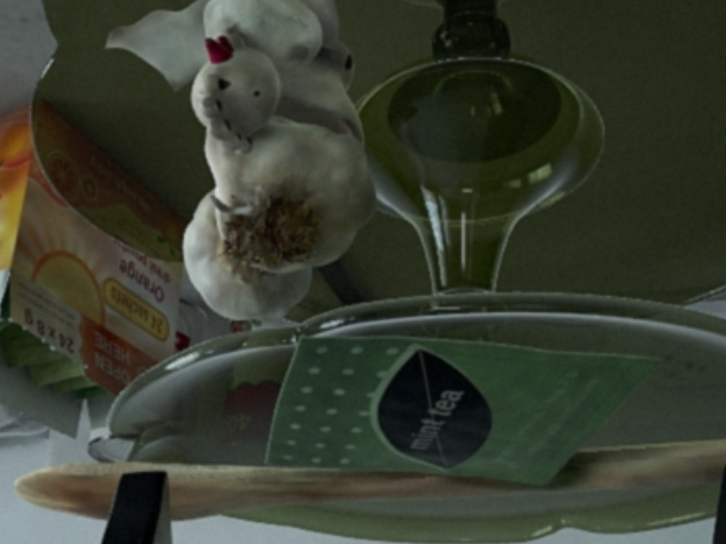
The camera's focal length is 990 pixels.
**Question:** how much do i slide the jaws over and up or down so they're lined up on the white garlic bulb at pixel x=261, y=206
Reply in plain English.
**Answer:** Needs 27 millimeters to the left and 27 millimeters up to point at the white garlic bulb at pixel x=261, y=206.

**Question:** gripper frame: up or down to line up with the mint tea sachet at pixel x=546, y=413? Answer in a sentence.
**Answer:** In the tool frame, pointing straight at the mint tea sachet at pixel x=546, y=413 requires the gripper to move down.

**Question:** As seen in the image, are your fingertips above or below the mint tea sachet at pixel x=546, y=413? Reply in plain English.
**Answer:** The fingertips appear below the mint tea sachet at pixel x=546, y=413 in the image.

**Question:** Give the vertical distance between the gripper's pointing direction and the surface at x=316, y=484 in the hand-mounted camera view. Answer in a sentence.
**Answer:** Nudge it 59 millimeters down.

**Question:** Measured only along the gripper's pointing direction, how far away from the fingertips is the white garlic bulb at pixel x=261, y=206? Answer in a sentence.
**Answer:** The white garlic bulb at pixel x=261, y=206 is 123 millimeters ahead.

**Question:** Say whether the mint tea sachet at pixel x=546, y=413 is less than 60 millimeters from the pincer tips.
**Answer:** nope

